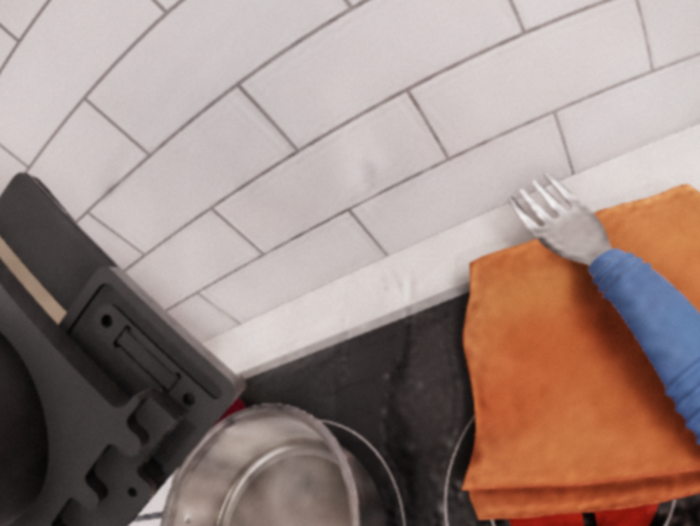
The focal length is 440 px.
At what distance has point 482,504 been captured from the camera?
4.67 inches

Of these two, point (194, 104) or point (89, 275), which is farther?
point (194, 104)

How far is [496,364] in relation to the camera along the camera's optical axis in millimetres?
142

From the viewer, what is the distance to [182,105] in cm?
15.5

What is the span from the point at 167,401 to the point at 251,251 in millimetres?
124

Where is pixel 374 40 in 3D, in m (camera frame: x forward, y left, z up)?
(0.143, -0.009, 0.078)

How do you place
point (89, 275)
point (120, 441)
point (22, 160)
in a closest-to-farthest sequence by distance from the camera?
point (120, 441)
point (89, 275)
point (22, 160)

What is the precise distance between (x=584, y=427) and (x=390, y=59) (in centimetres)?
13.6

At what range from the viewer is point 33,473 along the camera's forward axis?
0.243 feet

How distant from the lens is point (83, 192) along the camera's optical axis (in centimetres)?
17.8

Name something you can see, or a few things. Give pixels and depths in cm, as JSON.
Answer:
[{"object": "silver saucepan", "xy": [275, 500], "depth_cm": 16.3}, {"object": "blue handled fork", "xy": [693, 347], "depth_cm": 9.3}]

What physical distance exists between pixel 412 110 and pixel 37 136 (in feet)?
0.512

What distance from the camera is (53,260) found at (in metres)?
0.109

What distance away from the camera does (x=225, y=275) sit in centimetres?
22.5

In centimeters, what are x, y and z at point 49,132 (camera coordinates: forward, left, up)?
(15.3, 12.5, 6.0)

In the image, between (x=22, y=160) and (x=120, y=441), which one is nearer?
(x=120, y=441)

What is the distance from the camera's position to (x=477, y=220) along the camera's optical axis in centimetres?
20.2

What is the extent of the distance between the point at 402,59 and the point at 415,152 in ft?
0.136
